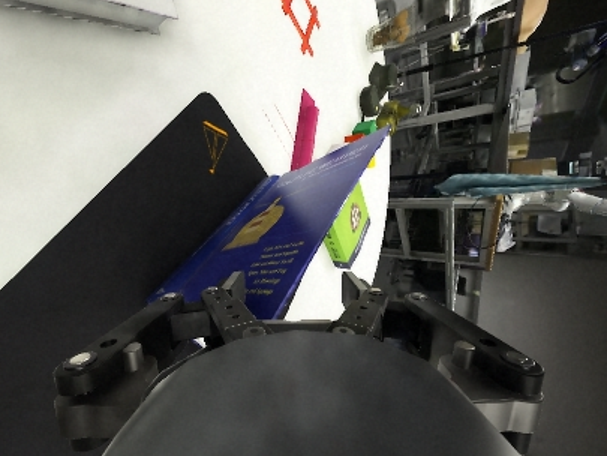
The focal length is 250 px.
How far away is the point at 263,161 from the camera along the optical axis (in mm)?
432

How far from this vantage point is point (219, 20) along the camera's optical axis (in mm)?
355

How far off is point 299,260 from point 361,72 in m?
0.764

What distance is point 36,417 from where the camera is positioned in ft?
0.635

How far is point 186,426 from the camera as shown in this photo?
0.025 meters

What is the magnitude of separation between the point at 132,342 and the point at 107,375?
0.47 inches

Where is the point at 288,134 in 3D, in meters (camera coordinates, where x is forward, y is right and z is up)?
(0.488, -0.032, 0.170)

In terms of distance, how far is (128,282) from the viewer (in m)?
0.256

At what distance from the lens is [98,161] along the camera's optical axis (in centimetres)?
23.8

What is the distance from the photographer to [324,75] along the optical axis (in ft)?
1.936

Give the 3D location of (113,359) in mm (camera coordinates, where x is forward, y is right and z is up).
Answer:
(68, -57, -39)

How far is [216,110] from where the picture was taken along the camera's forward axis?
1.147 feet

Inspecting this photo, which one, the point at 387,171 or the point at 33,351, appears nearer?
the point at 33,351

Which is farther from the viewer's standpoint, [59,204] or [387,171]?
[387,171]

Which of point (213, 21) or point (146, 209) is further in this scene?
point (213, 21)

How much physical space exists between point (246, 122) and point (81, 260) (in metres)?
0.285

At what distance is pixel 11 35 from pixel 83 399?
0.286 meters

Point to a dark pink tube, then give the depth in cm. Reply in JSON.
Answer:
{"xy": [304, 156], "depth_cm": 49.7}
